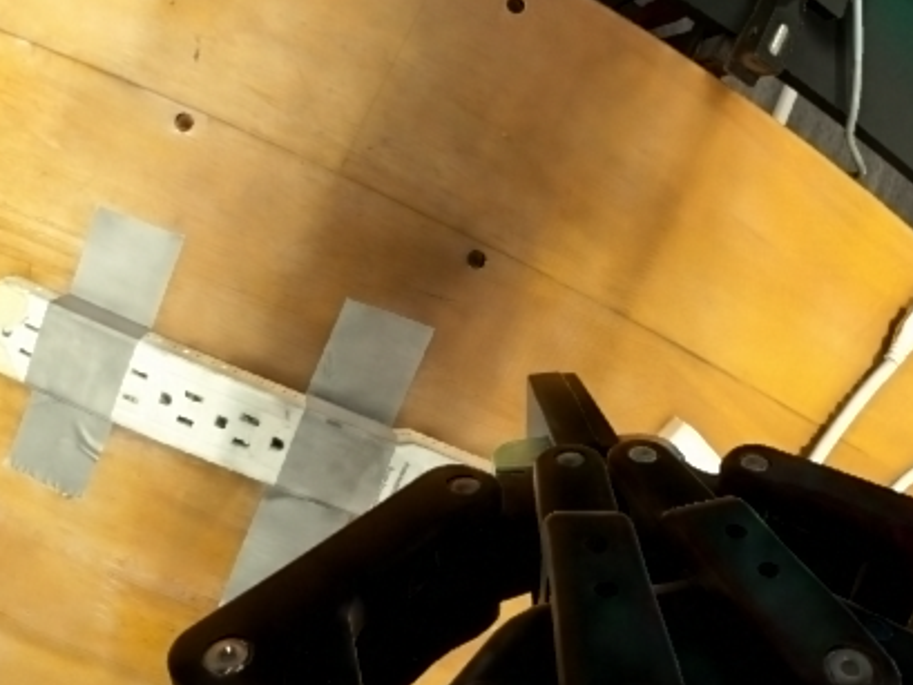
Query: Which is nearer the fingertip pads, the white power strip at (181, 387) or the white power cord at (909, 338)?
(A) the white power strip
(B) the white power cord
Result: (A) the white power strip
Query: Which is nearer the fingertip pads, pixel (358, 121) or pixel (36, 206)?
(A) pixel (358, 121)
(B) pixel (36, 206)
Result: (A) pixel (358, 121)
Query: How far would my fingertips travel in a straight line to get to the duct tape at (61, 447)?
(A) 29.0cm
(B) 48.7cm
Result: (A) 29.0cm
